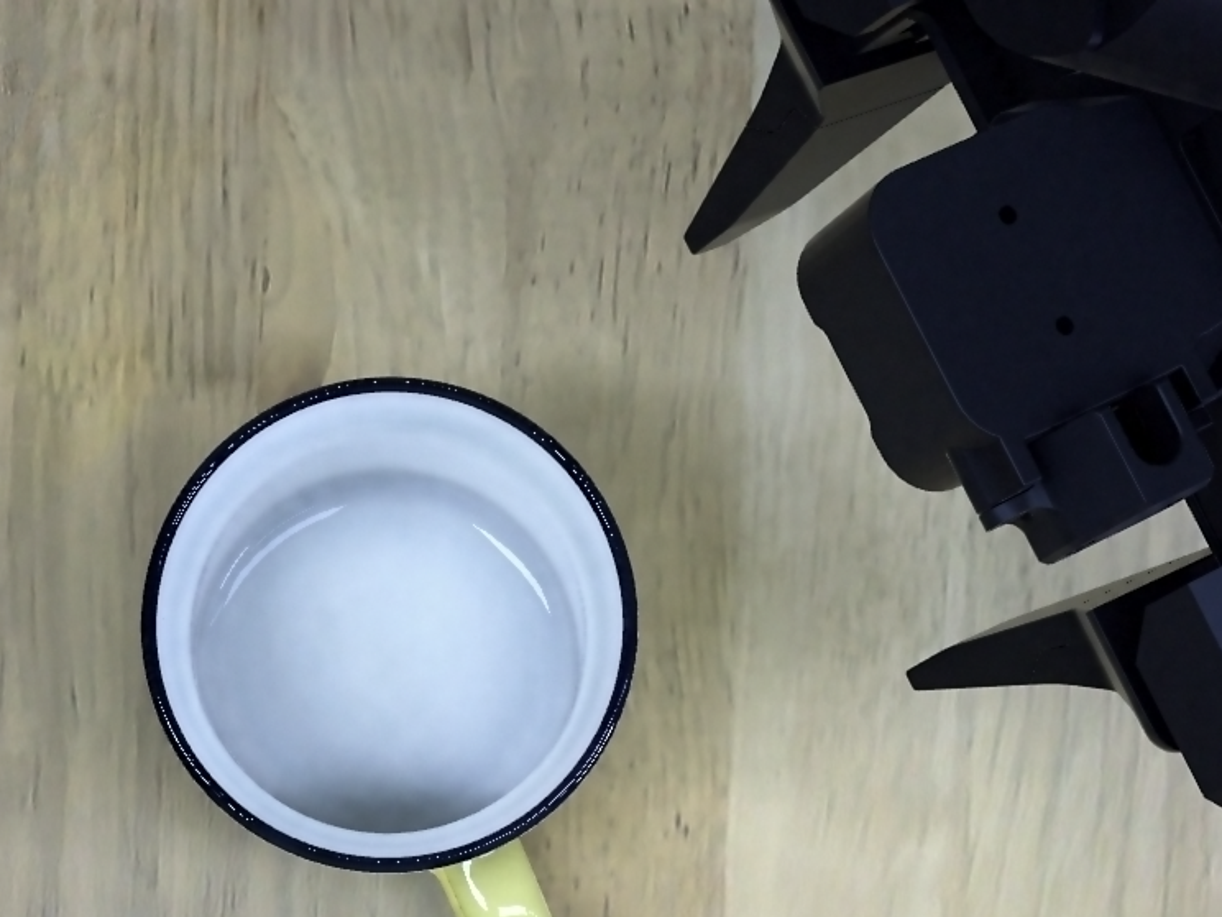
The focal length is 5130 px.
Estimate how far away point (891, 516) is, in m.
1.08
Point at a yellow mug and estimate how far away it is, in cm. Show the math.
Pixel: (436, 633)
Edges: (341, 869), (437, 381)
Span in the image = √((437 - 341)² + (869 - 381)²) = 497 px
True span ≈ 9.6 cm
Distance = focal length · true span / span in the image = 5130 · 9.6 / 497 = 99.1 cm
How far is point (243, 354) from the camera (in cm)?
108.0
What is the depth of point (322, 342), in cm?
108.1
